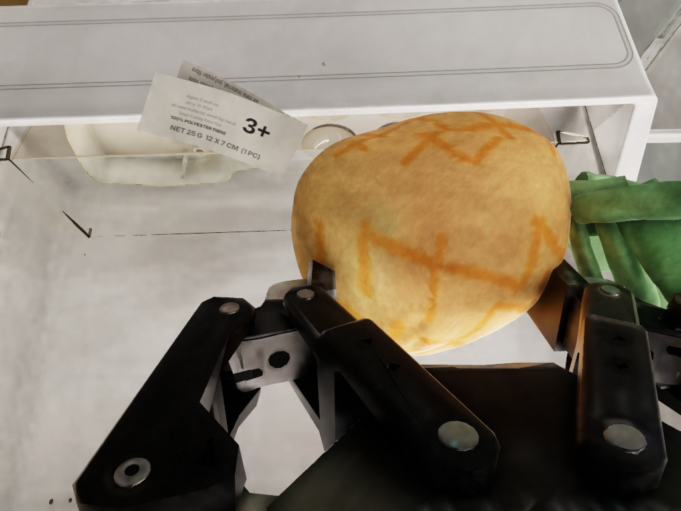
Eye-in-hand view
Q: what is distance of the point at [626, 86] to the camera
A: 253 millimetres
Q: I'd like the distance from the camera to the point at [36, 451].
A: 343 millimetres
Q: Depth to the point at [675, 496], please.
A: 73 millimetres
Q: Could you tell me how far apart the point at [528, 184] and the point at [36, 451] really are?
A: 372 millimetres
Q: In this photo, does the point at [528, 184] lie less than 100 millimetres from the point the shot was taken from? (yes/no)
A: no
